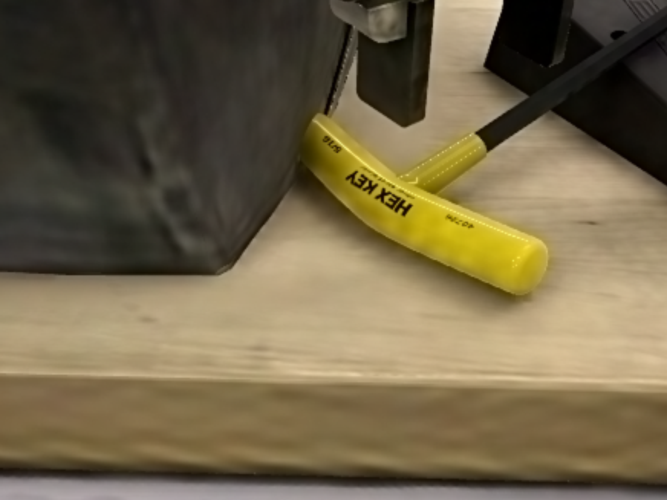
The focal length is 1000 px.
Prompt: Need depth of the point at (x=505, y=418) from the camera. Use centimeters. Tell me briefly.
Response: The depth of the point at (x=505, y=418) is 29.2 cm.

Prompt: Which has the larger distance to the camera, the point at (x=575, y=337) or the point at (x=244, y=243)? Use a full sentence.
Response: Comparing the point at (x=244, y=243) and the point at (x=575, y=337), the more distant object is the point at (x=244, y=243).

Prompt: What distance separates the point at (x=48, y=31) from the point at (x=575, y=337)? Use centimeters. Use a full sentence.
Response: From the point at (x=48, y=31) to the point at (x=575, y=337) it is 18.0 cm.

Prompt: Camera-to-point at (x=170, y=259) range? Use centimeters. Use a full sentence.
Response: The distance between the lens and the point at (x=170, y=259) is 34.0 cm.

